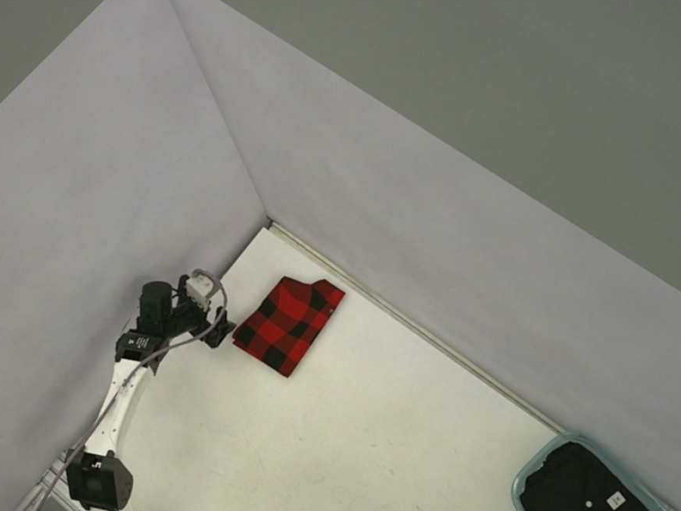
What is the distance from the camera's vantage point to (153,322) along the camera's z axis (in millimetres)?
1420

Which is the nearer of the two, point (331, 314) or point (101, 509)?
point (101, 509)

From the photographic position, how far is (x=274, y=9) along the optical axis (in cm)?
292.1

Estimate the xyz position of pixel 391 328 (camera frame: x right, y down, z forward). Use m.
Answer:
(0.119, 0.171, 1.730)

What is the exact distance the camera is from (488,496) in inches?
63.13

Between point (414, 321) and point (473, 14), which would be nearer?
point (414, 321)

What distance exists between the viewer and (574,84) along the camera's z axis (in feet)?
8.92

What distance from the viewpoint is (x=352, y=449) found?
1.66m

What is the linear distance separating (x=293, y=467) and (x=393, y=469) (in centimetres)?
22.2

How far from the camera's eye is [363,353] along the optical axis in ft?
5.64

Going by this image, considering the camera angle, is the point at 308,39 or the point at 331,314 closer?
the point at 331,314

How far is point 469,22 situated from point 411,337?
158.2cm

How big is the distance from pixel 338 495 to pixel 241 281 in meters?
0.54

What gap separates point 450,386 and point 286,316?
1.335 ft

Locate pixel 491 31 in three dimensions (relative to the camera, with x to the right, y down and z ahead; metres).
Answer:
(0.571, -0.850, 2.812)

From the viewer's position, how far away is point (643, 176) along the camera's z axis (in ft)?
8.49

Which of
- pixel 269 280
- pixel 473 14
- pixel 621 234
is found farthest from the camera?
pixel 473 14

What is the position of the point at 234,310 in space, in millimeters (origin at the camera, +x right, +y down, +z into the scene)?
(-252, 131, 1775)

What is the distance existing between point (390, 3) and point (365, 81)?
0.35 meters

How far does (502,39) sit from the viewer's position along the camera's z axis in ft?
9.18

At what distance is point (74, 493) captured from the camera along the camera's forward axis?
1.31 m

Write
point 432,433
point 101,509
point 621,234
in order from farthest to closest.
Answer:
point 621,234, point 432,433, point 101,509

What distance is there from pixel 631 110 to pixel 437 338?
56.47 inches
